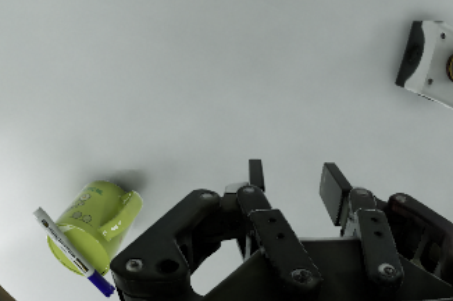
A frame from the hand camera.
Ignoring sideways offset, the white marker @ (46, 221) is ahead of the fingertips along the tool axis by 4.6 cm.
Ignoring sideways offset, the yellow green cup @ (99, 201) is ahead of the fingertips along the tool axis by 10.8 cm.
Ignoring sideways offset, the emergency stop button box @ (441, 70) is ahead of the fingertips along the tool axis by 9.0 cm.
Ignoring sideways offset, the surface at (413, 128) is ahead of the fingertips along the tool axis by 15.1 cm.
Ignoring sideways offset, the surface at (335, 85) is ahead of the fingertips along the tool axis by 14.8 cm.
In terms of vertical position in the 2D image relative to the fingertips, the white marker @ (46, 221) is further down.
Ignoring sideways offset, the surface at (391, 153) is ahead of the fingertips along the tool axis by 15.3 cm.
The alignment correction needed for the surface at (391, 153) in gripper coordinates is 15.6 cm right and 4.2 cm down.
